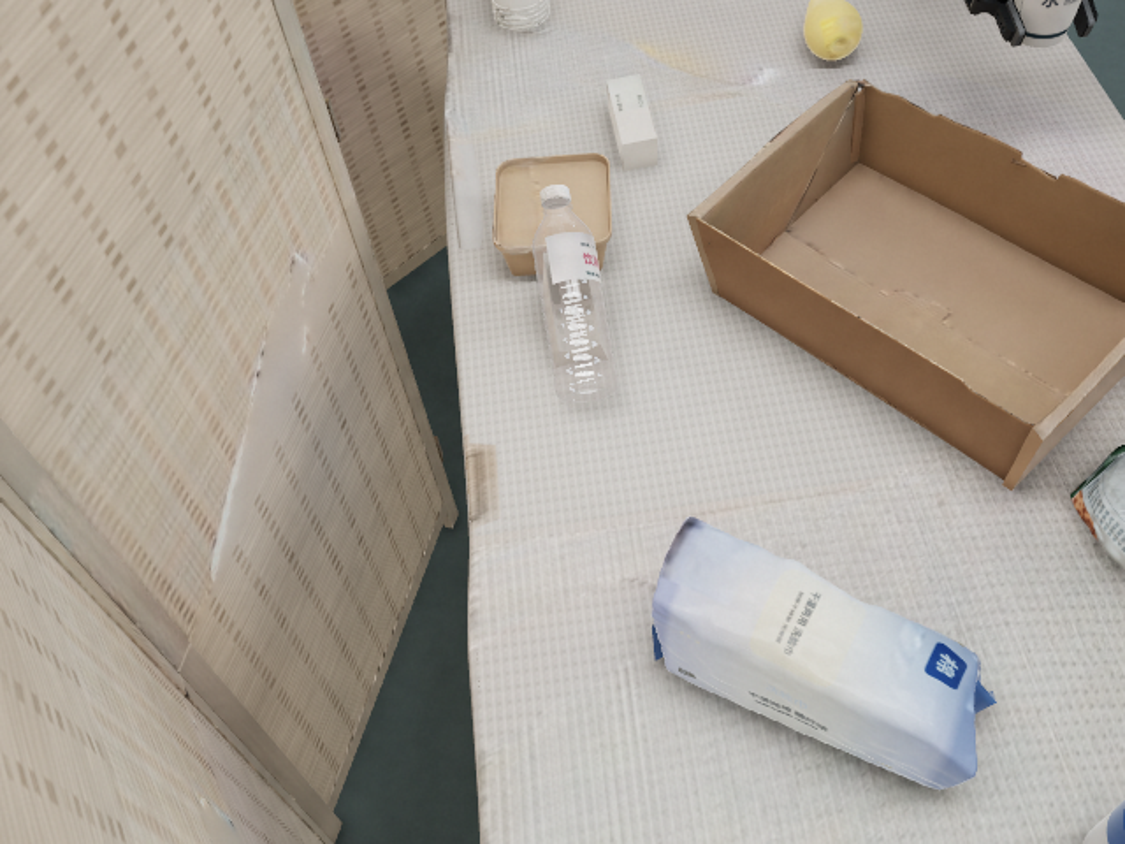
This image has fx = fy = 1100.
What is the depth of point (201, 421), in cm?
102.3
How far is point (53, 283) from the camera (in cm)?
80.5
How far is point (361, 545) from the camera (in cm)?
144.1
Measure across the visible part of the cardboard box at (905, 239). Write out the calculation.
Actual size ≈ 38.1 cm
Edge pixels: (764, 146), (1119, 381)
Size in pixels = sqrt((1119 - 764)^2 + (381 - 146)^2) = 426 px
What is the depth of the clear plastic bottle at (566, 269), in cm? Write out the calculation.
Actual size ≈ 19.3 cm
Edge pixels: (555, 198), (589, 402)
Size in pixels = sqrt((589 - 555)^2 + (402 - 198)^2) = 207 px
Distance = focal length * actual size / size in pixels = 1100 * 19.3 / 207 = 102.6 cm
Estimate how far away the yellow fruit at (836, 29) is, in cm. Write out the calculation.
Actual size ≈ 6.5 cm
Edge pixels: (803, 29), (863, 29)
Size in pixels = 863 - 803 = 60 px
Distance = focal length * actual size / size in pixels = 1100 * 6.5 / 60 = 119.2 cm
